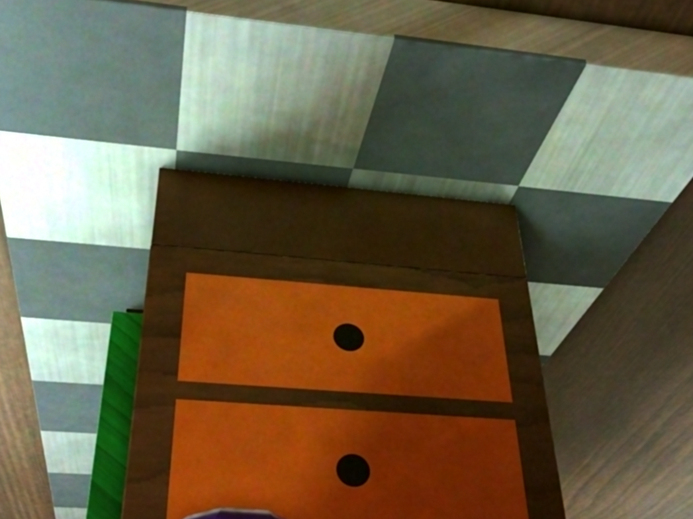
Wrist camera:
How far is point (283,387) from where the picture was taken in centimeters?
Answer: 14.0
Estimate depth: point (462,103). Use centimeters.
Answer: 14.8
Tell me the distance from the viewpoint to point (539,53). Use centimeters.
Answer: 14.1
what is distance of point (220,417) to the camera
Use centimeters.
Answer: 13.5
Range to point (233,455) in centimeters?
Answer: 13.3
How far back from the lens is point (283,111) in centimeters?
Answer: 14.8
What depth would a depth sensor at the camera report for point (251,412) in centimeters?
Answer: 13.7
